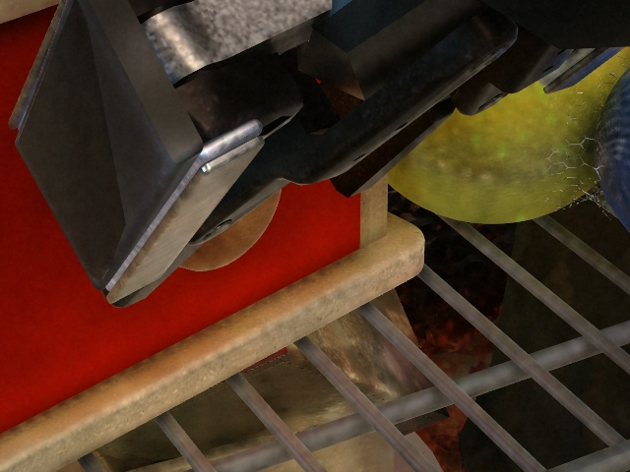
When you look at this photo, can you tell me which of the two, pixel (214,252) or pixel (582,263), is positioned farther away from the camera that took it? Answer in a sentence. When pixel (214,252) and pixel (582,263) are compared by camera distance, the farther is pixel (582,263).
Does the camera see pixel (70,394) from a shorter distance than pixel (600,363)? Yes.
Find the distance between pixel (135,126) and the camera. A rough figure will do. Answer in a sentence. The estimated depth of pixel (135,126) from the camera is 0.23 m.
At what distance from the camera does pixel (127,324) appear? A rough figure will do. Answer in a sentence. The camera's distance to pixel (127,324) comes out to 0.37 m.
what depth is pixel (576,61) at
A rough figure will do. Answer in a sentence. The image puts pixel (576,61) at a depth of 0.33 m.
